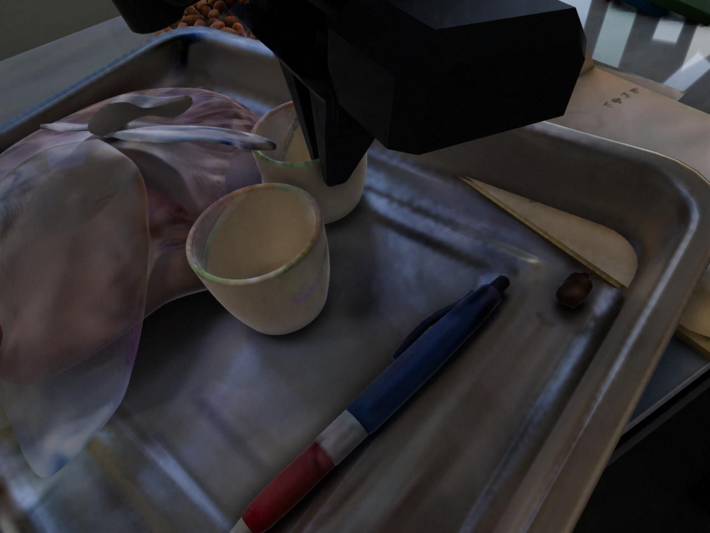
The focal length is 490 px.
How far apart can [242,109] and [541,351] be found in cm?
22.7

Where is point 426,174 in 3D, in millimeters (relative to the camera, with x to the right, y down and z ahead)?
(41, -53, 281)

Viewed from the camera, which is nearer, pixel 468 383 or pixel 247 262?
pixel 468 383

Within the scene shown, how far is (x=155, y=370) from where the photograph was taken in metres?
0.224

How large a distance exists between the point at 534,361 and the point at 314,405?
92 mm

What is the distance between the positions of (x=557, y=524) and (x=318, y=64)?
0.156 metres

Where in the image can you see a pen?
[354,418]

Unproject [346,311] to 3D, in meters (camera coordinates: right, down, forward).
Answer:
(-0.004, 0.021, 0.228)

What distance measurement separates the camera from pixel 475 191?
26.5 cm

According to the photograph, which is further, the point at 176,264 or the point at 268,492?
the point at 176,264

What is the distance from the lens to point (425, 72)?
0.355 ft

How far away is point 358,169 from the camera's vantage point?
24.4cm

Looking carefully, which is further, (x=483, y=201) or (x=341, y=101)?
(x=483, y=201)

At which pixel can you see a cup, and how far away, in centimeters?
[260, 244], 23.6 centimeters

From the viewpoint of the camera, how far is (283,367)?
8.44 inches

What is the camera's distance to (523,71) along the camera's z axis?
0.120 m

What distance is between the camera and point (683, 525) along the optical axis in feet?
1.790

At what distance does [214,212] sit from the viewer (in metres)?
0.213

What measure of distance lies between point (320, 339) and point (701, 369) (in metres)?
0.153
